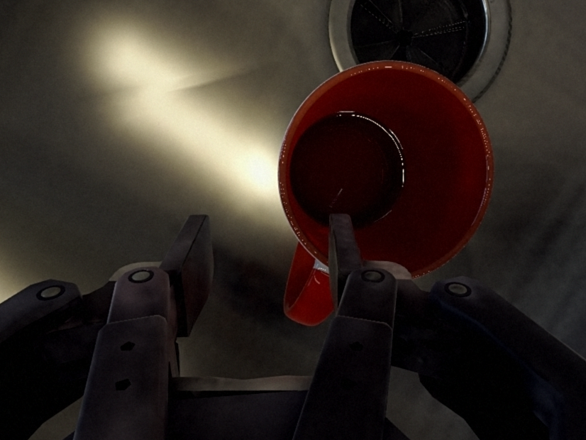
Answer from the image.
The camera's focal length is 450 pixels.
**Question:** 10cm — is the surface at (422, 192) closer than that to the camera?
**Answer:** No

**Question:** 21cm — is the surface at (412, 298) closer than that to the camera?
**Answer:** Yes

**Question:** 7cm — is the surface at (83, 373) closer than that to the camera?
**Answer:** No

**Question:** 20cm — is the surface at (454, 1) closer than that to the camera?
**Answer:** No

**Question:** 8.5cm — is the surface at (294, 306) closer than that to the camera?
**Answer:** No

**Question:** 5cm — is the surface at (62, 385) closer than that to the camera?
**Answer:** No

